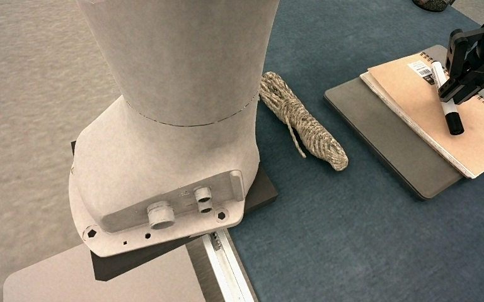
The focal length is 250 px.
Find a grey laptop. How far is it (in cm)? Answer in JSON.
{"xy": [369, 109], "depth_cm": 38.4}
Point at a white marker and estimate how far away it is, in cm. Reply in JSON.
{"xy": [438, 75], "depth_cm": 39.7}
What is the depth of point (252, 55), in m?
0.14
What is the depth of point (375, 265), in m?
0.28
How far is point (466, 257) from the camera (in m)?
0.29
